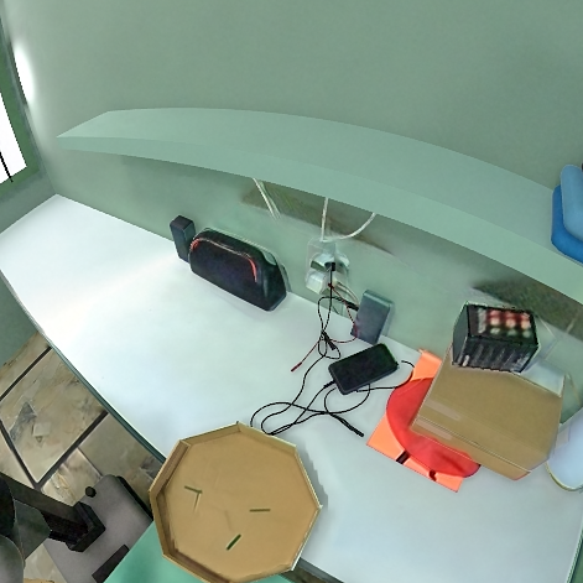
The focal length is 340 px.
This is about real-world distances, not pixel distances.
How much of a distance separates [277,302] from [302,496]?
0.499 metres

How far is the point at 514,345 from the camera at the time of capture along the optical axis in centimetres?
49.3

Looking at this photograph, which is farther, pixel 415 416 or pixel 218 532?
pixel 415 416

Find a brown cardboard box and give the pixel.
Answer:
(483, 459)

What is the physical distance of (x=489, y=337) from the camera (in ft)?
1.650

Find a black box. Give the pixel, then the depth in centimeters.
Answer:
(488,347), 51.1 centimeters

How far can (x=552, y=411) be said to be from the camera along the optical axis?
0.486 metres

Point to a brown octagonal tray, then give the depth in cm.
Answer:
[225, 526], 51.6 cm

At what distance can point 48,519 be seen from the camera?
65.5 centimetres

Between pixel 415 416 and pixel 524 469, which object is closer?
pixel 524 469

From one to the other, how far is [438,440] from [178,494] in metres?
0.537

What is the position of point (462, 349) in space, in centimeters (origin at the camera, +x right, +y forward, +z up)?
(29.8, 53.5, -9.6)

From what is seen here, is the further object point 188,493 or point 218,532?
point 188,493

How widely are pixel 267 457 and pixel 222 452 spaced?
0.096m

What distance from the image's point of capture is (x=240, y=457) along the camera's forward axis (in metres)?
0.620

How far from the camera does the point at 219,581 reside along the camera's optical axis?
0.438m

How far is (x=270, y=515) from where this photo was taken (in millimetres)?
532

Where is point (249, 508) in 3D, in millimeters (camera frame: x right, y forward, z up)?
(-81, 543, -402)

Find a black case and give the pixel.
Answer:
(250,285)

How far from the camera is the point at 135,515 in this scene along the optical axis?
94.8 centimetres

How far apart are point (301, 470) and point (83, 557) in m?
1.014
